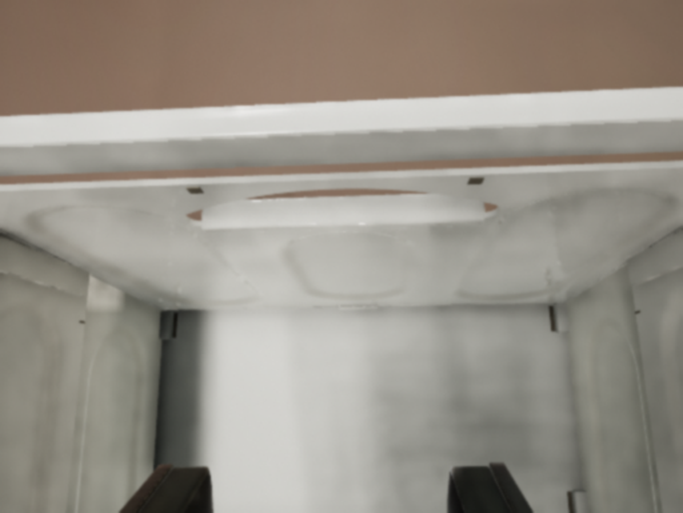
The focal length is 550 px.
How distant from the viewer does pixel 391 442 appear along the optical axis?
0.330 metres

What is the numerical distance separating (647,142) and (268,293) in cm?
20.8

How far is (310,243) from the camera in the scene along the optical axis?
0.732 feet

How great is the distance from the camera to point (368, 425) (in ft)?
1.093

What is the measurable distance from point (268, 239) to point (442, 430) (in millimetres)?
186

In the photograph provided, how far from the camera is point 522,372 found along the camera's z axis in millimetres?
334

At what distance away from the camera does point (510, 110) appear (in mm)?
137

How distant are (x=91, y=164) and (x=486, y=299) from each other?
0.241m

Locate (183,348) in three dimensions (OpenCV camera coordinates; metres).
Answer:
(-0.102, 0.059, 0.352)

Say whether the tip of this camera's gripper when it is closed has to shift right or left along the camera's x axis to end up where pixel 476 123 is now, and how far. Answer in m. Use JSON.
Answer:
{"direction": "right", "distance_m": 0.037}

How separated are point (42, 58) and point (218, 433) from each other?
32.1 cm

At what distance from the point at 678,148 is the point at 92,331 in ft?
0.849

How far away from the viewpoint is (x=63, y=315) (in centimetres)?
23.6

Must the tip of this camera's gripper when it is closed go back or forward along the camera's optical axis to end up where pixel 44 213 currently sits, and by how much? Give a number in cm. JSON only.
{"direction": "forward", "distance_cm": 2.1}

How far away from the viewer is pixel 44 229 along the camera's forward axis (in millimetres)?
202

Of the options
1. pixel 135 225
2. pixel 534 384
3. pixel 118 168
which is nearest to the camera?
pixel 118 168

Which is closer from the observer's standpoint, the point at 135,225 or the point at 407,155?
the point at 407,155

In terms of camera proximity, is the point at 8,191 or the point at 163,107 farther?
the point at 163,107

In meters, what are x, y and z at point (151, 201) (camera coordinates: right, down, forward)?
(-0.059, -0.017, 0.170)

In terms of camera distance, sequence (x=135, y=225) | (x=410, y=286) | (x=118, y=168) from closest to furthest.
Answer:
(x=118, y=168), (x=135, y=225), (x=410, y=286)

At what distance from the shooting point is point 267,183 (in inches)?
6.21

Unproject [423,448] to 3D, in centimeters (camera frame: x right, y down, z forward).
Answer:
(4.9, 11.5, 32.8)

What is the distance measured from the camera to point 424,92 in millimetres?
398

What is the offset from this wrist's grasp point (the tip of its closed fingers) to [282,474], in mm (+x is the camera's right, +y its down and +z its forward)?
(-33, 64, 165)

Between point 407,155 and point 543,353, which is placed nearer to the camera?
point 407,155

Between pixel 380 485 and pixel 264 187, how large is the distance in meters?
0.231

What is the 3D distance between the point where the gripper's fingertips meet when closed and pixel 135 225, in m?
0.113
